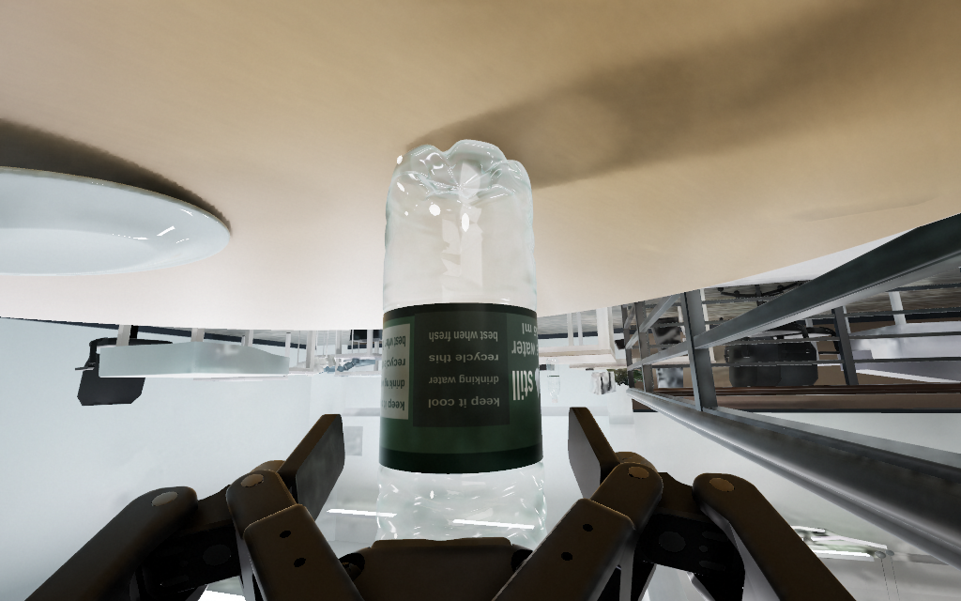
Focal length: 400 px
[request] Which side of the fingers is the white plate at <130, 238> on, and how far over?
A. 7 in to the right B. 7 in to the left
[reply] B. 7 in to the left
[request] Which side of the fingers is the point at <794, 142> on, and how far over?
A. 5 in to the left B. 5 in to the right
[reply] B. 5 in to the right
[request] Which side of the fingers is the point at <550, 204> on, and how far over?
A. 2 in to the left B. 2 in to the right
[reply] B. 2 in to the right
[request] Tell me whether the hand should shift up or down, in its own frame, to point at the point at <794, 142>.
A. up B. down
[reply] A. up
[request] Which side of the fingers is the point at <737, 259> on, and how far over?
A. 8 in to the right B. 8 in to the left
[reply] A. 8 in to the right
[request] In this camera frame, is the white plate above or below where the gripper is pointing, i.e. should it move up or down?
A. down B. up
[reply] B. up
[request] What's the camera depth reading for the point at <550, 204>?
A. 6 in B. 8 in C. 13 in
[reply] B. 8 in
